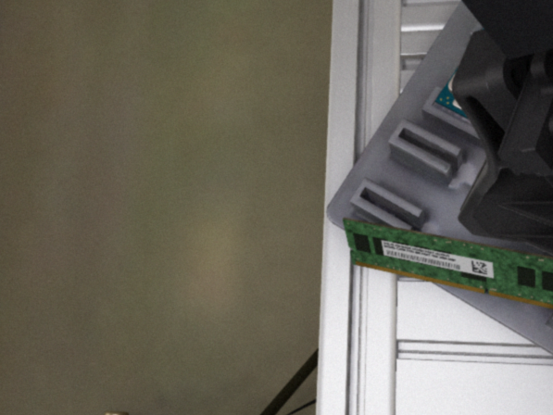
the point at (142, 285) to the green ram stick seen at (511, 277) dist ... 3 ft.
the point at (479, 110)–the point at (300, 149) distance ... 3 ft.
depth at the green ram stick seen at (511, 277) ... 1 ft.
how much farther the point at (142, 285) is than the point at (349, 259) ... 3 ft.
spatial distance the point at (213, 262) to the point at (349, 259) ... 3 ft.
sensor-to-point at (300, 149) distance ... 4 ft.
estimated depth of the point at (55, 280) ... 4 ft.
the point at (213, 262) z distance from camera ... 4 ft.
